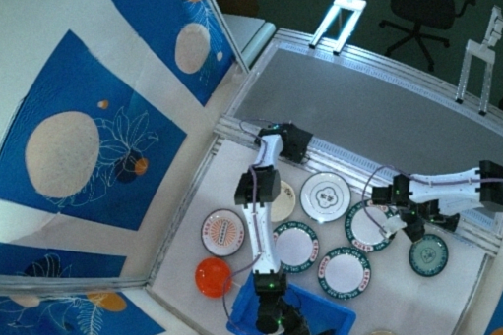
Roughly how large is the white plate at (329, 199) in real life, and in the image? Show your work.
Actual size ≈ 17.9 cm
Opposite edges: (302, 208), (348, 185)
Size in pixels = √((348 − 302)² + (208 − 185)²) = 51 px
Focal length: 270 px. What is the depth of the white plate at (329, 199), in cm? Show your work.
Depth = focal length × actual size / size in pixels = 270 × 17.9 / 51 = 94.8 cm
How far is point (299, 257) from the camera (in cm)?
92.0
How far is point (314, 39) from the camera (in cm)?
109.7
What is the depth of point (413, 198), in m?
0.605
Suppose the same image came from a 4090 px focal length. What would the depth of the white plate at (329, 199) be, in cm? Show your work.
Depth = focal length × actual size / size in pixels = 4090 × 17.9 / 51 = 1435.5 cm
